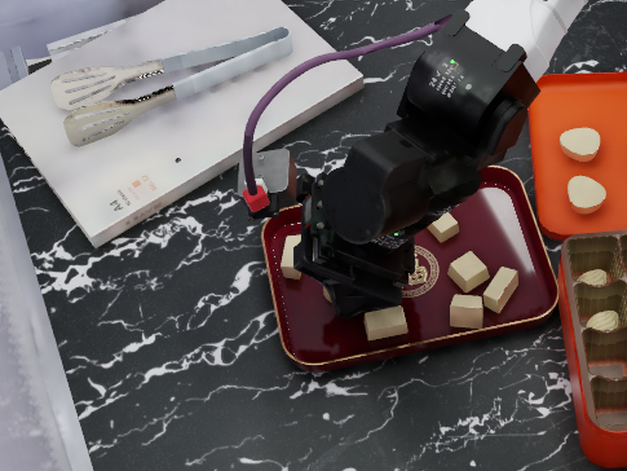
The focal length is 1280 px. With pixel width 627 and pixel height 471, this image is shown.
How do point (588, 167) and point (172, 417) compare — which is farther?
point (588, 167)

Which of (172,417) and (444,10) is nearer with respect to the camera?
(172,417)

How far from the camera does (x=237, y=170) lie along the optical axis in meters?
1.216

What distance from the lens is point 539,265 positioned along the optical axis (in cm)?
111.2

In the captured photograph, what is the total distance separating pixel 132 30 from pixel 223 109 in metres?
0.164

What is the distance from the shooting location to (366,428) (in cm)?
104.5

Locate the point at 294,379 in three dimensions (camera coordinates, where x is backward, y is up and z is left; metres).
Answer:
(-1.079, -0.122, 0.016)

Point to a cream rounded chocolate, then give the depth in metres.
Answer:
(579, 192), 1.137 metres

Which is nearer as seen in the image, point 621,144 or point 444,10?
point 621,144

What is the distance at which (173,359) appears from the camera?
1103 mm

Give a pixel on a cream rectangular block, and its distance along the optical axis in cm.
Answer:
(498, 294), 107.8 cm

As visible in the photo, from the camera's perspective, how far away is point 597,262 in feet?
3.545

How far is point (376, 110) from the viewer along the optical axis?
1.240 m

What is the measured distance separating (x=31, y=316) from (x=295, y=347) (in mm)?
253

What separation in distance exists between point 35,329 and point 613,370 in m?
0.510

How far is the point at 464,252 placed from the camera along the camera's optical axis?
3.707 feet

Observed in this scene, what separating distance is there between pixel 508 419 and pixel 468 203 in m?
0.217

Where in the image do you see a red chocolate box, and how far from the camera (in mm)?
(613, 450), 977 mm

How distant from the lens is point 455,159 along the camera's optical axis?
919 millimetres

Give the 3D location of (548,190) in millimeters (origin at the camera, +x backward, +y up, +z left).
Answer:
(-1163, 41, -214)
